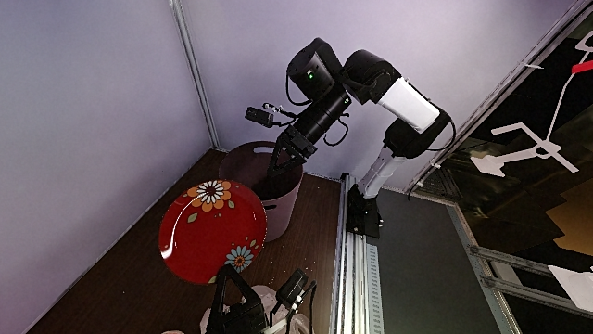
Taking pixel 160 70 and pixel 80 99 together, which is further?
pixel 160 70

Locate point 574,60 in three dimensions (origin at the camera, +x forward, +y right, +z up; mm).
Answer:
(892, 1441, 551)

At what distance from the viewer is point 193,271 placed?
25.5 cm

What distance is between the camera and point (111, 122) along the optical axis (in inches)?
18.83

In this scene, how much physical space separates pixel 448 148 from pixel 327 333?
718mm

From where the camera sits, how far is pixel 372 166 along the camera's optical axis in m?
0.549

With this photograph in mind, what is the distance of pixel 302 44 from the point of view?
0.555 m

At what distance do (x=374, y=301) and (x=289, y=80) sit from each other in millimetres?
789

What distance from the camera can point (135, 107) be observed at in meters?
0.528

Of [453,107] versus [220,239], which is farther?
[453,107]

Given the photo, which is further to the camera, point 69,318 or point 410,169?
point 410,169

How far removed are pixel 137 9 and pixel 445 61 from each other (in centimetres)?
87.6

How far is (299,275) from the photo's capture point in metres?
0.268

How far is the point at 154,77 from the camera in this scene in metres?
0.559

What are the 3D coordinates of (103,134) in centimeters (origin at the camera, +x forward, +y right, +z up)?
(46.8, -52.6, 8.7)

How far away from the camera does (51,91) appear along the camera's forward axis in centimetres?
36.3

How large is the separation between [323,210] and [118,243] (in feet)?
2.337
